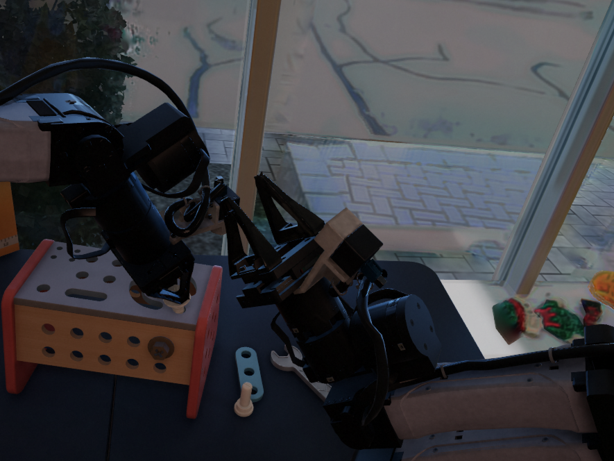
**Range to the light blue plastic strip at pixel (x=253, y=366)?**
86.0 cm

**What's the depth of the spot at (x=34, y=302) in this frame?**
69.3 cm

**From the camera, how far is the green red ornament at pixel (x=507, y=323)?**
163.6 cm

